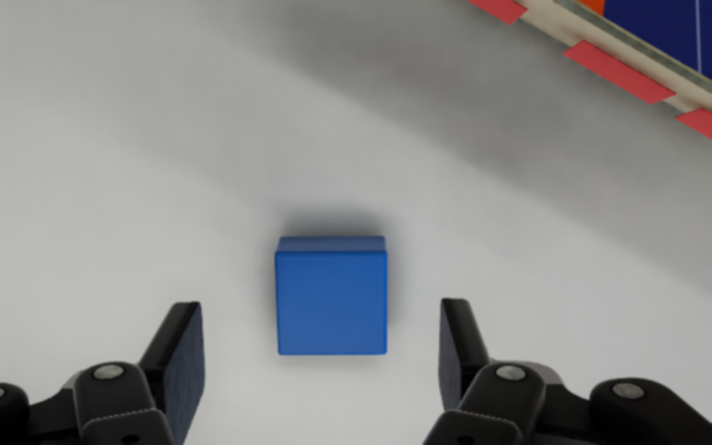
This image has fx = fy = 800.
The camera sees the blue block at [348, 275] at a depth of 20.7 centimeters.
From the blue block at [348, 275] to the spot at [25, 127] it is 9.4 centimeters.
The depth of the spot at [150, 37] is 20.6 centimeters.
